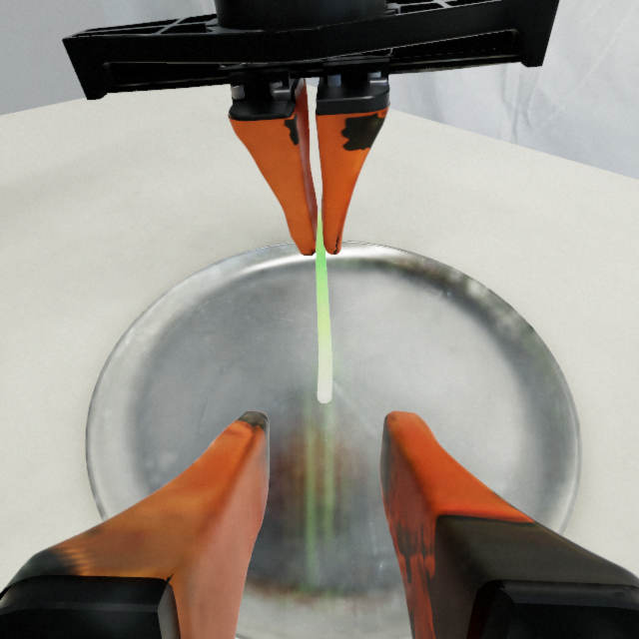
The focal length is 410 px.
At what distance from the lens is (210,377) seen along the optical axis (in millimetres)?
246

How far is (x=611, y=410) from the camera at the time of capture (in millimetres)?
232

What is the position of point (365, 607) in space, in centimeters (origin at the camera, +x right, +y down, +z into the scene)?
(1.8, 11.5, 16.2)

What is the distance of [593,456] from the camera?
0.696ft

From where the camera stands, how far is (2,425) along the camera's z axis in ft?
0.73

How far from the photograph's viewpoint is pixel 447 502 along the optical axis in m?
0.07

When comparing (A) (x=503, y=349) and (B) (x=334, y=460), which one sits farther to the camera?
(A) (x=503, y=349)

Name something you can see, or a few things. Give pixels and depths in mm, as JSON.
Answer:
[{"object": "long thin green stalk", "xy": [324, 317], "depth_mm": 157}]

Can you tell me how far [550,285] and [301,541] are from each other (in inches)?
10.31

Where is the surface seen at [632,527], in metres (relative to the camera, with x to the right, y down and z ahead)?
(0.144, 0.096, 0.187)

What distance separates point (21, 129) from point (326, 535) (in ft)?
2.15

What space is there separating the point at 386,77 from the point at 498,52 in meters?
0.04

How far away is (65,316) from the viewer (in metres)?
0.29

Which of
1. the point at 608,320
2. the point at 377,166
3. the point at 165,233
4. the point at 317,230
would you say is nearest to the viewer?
the point at 317,230

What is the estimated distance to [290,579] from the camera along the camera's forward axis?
0.558 ft

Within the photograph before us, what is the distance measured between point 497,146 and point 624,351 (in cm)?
34.8

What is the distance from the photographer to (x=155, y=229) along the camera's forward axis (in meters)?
0.37

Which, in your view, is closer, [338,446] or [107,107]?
[338,446]
